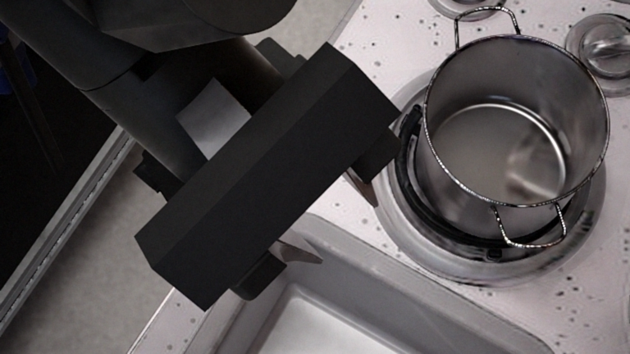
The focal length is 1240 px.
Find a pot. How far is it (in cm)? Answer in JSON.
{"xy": [519, 127], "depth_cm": 68.1}
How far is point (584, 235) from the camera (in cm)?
67.1
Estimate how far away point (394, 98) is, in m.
0.696
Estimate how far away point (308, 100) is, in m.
0.389
